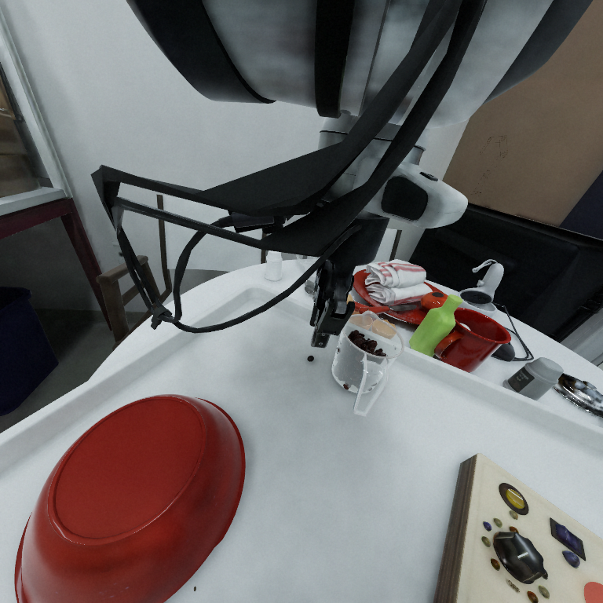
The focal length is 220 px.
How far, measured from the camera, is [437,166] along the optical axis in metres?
1.067

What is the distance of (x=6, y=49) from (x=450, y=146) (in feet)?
5.226

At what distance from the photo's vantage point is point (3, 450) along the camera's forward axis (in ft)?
0.613

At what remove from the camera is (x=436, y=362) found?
0.352 m

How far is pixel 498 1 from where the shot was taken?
0.064m

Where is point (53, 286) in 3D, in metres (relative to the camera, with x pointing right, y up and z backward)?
(-1.279, 0.075, -1.140)

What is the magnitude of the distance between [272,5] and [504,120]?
120.3 centimetres

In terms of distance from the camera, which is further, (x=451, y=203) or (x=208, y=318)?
(x=208, y=318)

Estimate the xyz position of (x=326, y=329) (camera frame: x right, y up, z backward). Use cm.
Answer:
(2.7, -3.0, -23.8)

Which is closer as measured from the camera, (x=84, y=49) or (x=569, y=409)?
(x=569, y=409)

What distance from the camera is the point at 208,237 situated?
3.229ft

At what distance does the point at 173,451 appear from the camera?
17.5 centimetres

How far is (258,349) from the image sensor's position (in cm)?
34.9

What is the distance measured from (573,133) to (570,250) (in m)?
0.334

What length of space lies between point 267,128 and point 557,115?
3.112 ft

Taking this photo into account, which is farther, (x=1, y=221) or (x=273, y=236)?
(x=1, y=221)

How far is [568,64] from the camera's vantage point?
647 millimetres

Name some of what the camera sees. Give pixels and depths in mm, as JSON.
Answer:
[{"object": "green bottle", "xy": [425, 345], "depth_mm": 383}, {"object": "clear measuring cup", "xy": [373, 381], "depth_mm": 245}, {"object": "tea towel", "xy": [384, 294], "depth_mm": 506}, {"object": "white container", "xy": [272, 268], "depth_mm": 523}]
